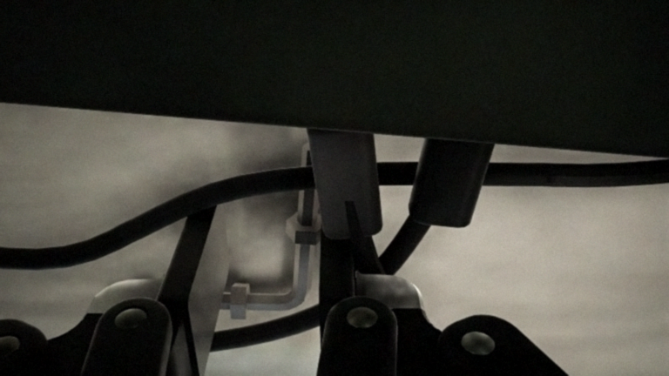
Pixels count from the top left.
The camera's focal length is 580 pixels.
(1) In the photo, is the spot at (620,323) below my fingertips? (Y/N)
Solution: Y.
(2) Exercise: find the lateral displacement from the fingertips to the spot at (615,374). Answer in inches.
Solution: Looks like 4.0 in to the right.
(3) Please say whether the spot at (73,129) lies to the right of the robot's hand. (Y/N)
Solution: N.
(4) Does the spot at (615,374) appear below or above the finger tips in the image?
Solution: The spot at (615,374) appears below the finger tips in the image.
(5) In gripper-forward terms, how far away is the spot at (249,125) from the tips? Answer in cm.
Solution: I'd say 0.8 cm.
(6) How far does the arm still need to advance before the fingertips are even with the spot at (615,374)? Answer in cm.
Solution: Approximately 0.8 cm.
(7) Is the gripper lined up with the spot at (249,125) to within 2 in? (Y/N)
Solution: Y.
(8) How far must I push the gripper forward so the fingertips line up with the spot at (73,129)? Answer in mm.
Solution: 8 mm.
